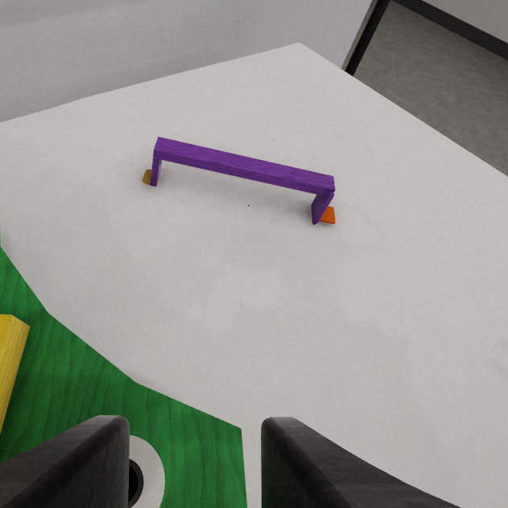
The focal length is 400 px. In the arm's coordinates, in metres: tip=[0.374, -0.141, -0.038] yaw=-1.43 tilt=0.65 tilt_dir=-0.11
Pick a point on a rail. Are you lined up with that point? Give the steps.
Rail: at (298, 181)
Where the gripper would land if lowered vertically: (165, 504)
Error right in the picture ≈ 0.104 m
Error up in the picture ≈ 0.235 m
Picture right, in the arm's axes = (cos(yaw), sin(yaw)) = (cos(-1.43), sin(-1.43)) = (0.140, -0.990)
Picture up, in the arm's axes = (-sin(yaw), cos(yaw)) = (0.990, 0.140)
Move = error right · picture right + error up · picture up = 0.104 · (0.140, -0.990) + 0.235 · (0.990, 0.140) = (0.247, -0.070) m
Goal = tip + move = (0.374, -0.141) + (0.247, -0.070) = (0.621, -0.211) m
Distance to move = √(0.247² + (-0.070)²) = 0.257 m
Lined up (within 0.02 m)? 0.257 ≥ 0.02, so no
